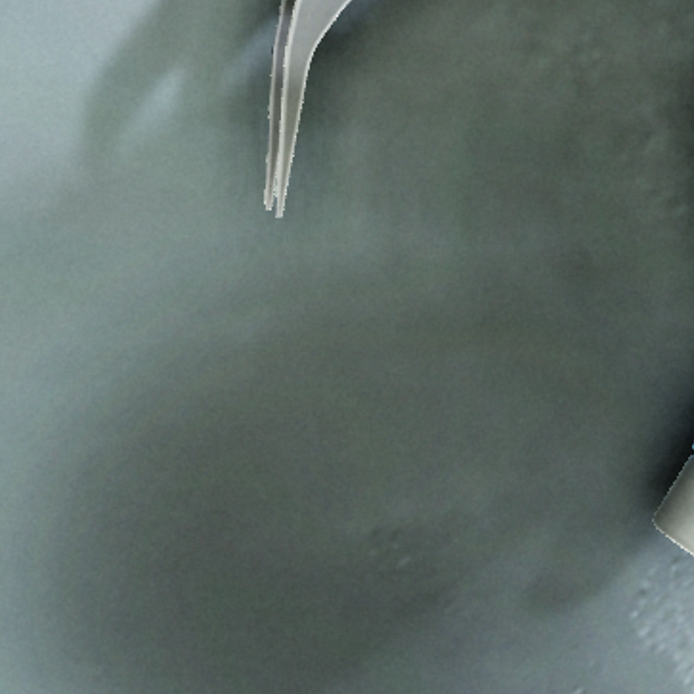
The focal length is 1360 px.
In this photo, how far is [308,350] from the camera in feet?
0.467

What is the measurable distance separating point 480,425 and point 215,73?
4.8cm

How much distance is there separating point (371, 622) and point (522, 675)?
20mm

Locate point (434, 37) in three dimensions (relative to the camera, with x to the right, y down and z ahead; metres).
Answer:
(0.009, -0.032, 0.137)

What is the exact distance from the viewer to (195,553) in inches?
5.73

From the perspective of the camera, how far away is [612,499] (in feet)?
0.515

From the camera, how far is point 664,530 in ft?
0.496

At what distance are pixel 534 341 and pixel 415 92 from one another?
0.101 feet

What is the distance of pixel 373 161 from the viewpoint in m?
0.139

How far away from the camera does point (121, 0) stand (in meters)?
0.128

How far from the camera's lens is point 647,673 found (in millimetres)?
164

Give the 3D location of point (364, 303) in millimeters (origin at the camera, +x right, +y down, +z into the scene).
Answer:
(2, -5, 143)

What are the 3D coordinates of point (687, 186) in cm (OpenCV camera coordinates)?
(3.8, -1.8, 14.9)

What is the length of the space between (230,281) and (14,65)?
30mm

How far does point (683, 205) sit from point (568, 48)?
0.023 metres

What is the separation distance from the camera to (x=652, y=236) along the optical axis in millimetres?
149

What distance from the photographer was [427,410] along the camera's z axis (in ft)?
0.485
